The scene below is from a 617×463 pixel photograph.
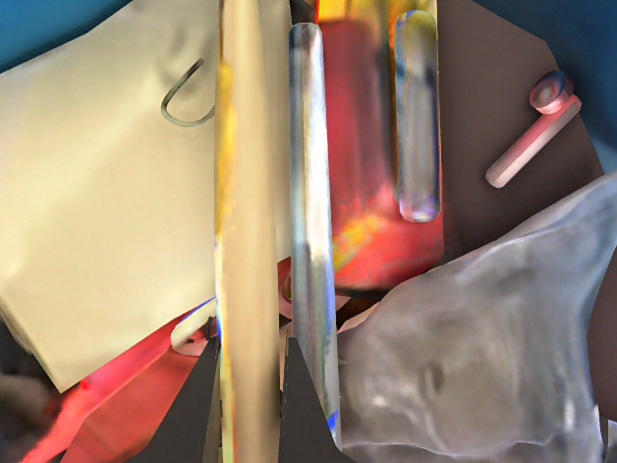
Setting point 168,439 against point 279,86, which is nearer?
point 168,439

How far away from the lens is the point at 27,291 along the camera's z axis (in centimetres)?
18.5

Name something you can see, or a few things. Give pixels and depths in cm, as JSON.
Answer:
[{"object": "slim silver rod", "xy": [308, 162], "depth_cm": 15.2}]

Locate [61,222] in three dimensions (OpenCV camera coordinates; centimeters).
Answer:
(-6.2, -0.2, 18.5)

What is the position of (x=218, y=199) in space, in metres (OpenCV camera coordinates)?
(-0.014, -0.005, 0.115)

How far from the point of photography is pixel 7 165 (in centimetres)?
18.5

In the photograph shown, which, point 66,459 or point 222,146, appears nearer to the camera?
point 222,146

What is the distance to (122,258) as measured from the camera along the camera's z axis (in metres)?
0.184

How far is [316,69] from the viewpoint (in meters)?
0.150

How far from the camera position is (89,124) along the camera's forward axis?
0.185 m

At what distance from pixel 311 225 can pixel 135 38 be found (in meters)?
0.070

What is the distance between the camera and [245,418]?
0.110 m

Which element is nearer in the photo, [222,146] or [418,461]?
[222,146]

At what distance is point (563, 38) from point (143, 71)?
3.98 inches

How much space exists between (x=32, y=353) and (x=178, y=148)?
0.213 ft

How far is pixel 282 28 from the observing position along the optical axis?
17.2cm

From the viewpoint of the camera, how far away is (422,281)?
0.160m
